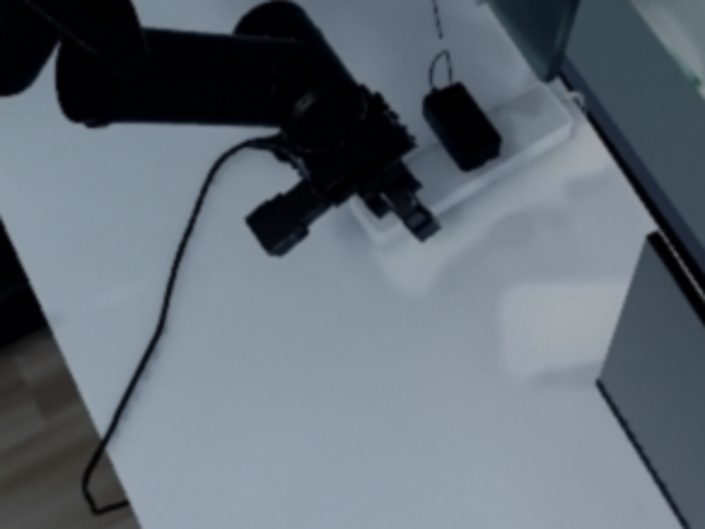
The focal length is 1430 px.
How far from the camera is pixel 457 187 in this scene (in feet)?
4.882

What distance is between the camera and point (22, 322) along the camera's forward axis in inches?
82.29

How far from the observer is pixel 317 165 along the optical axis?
1.244 metres

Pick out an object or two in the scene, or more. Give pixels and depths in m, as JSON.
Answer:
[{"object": "black power adapter", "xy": [440, 105], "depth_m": 1.480}]

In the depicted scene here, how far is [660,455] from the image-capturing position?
124.4 cm

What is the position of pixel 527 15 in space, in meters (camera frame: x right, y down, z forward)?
(0.183, -0.262, 1.512)

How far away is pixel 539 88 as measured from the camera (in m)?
1.535

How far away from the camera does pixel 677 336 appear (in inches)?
40.82

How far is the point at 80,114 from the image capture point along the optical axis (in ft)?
3.498

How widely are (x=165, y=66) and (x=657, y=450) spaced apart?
1.750 feet

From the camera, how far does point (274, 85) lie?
3.721 ft

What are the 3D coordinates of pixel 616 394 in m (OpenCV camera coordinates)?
(0.233, 0.115, 1.285)

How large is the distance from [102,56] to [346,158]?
31.2cm
